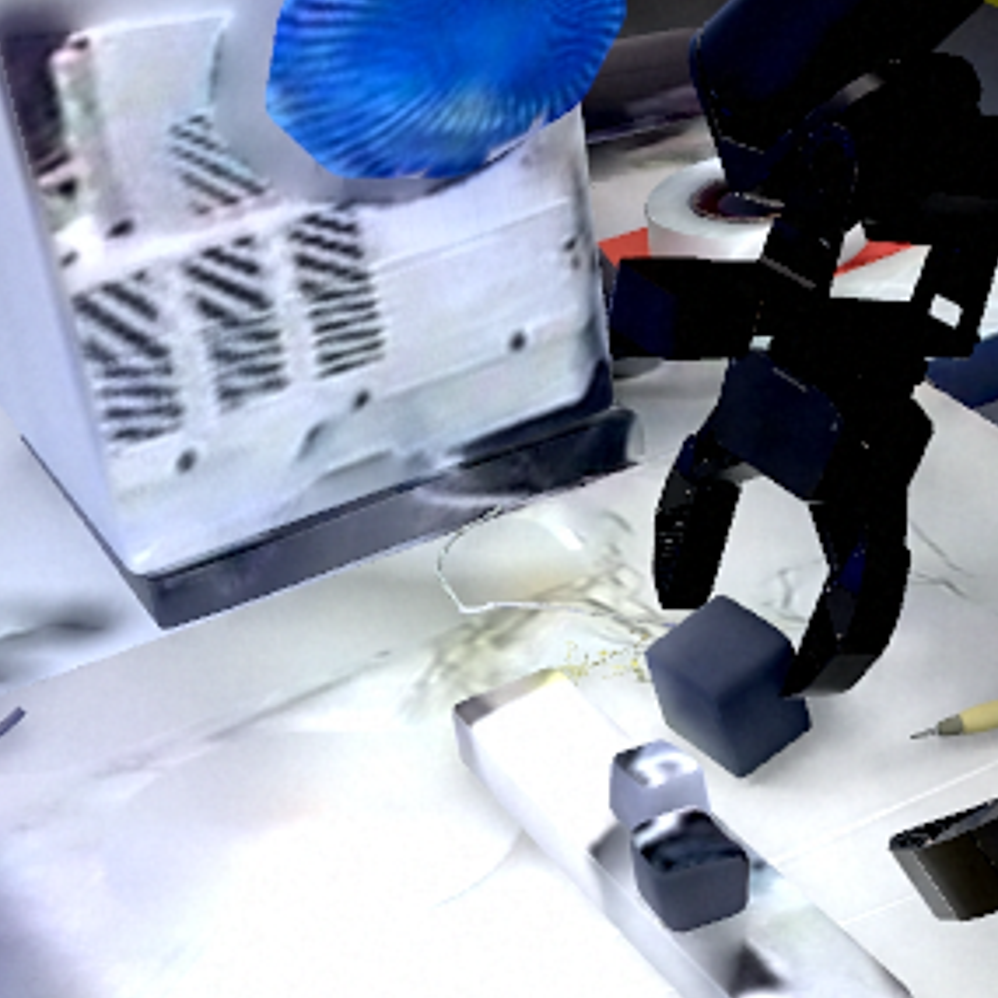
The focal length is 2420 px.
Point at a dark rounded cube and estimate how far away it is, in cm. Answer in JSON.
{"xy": [744, 681], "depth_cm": 108.0}
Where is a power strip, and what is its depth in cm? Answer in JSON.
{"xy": [730, 954], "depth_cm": 96.2}
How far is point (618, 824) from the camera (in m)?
1.044
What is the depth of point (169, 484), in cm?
126.3
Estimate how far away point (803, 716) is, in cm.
111.3
